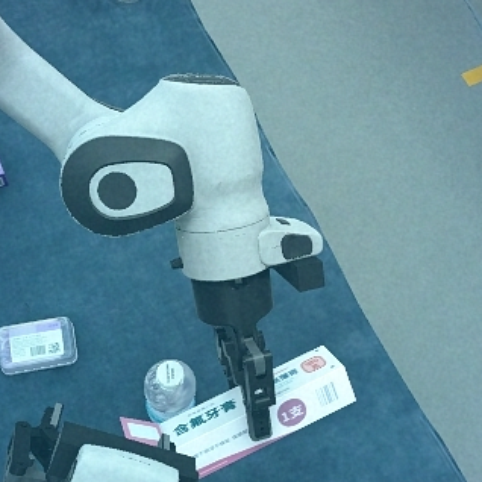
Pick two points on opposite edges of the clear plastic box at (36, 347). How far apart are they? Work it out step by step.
Actual size ≈ 6.2 cm
Endpoints: (32, 321), (40, 368)
Size in the image = √((40 − 32)² + (368 − 321)²) = 48 px
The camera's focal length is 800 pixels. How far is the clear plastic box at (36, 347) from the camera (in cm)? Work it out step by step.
Distance from the camera = focal length × actual size / size in the image = 800 × 6.2 / 48 = 103.3 cm
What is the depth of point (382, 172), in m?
2.090
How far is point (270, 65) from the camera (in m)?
2.183
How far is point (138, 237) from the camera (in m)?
1.131
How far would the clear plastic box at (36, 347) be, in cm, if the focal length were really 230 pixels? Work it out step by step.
Distance from the camera = focal length × actual size / size in the image = 230 × 6.2 / 48 = 29.7 cm
